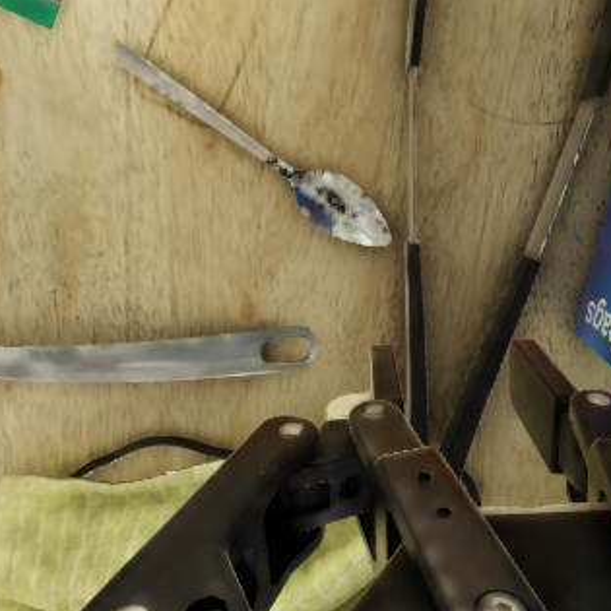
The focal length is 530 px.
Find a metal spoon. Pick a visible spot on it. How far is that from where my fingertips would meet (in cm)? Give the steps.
Where the fingertips would meet: at (449, 373), depth ≈ 16.6 cm
Metal spoon: at (334, 204), depth ≈ 25.3 cm
Forward = object depth - fingertip depth = 25.3 - 16.6 = 8.7 cm
Right of the fingertips ≈ -4.0 cm
Down from the fingertips ≈ -5.9 cm
Total distance = √(forward² + right² + down²) = √(8.7² + (-4.0)² + (-5.9)²) = 11.2 cm
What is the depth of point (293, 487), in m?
0.11
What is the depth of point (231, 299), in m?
0.26
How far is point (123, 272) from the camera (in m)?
0.26
